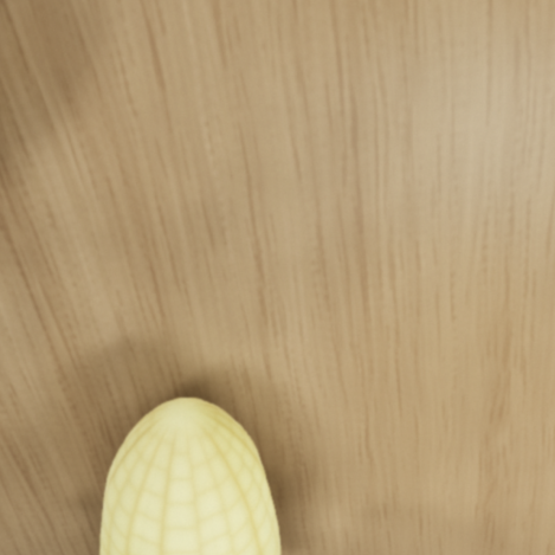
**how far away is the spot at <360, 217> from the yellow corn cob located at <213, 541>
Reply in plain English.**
Close to 5.5 cm.

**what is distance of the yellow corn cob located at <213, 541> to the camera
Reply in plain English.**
8.5 cm from the camera.

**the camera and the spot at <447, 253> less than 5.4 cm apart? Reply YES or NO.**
NO

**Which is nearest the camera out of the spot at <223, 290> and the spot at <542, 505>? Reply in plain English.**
The spot at <223, 290> is in front.

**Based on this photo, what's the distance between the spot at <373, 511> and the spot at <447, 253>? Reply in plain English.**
About 6.4 cm, straight-line.

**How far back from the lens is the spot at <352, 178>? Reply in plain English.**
Approximately 8.7 cm.

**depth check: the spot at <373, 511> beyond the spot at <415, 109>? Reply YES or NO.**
YES

